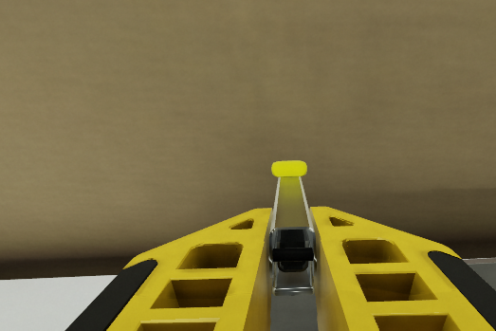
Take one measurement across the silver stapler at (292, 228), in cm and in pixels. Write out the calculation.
Real size ~ 1.0 cm
Endpoints: (270, 228), (313, 228)
Size in the image = 313 - 270 = 43 px
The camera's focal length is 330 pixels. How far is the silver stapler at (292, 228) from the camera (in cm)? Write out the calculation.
Depth = focal length * real size / size in the image = 330 * 1.0 / 43 = 7.7 cm
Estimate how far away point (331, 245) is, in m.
0.068
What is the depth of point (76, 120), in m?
0.235
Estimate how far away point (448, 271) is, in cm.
5.8
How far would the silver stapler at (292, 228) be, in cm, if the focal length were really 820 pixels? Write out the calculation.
Depth = focal length * real size / size in the image = 820 * 1.0 / 43 = 19.1 cm
